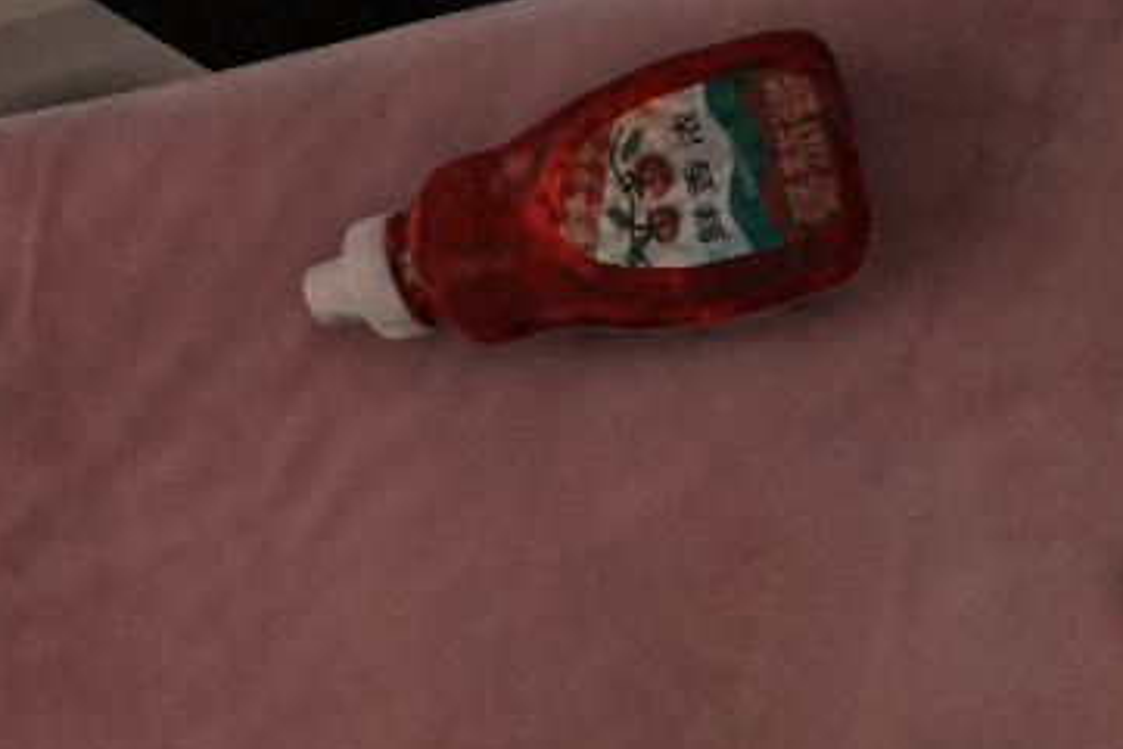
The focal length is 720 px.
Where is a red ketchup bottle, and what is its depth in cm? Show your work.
Position in the image: (664, 153)
Edge pixels: (388, 266), (858, 148)
Apparent size = sqrt((858 - 388)^2 + (266 - 148)^2) = 485 px
True size: about 14.1 cm
Depth = focal length * true size / apparent size = 720 * 14.1 / 485 = 20.9 cm
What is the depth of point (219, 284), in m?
0.266
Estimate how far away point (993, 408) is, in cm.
23.9
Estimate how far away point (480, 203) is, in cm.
21.3
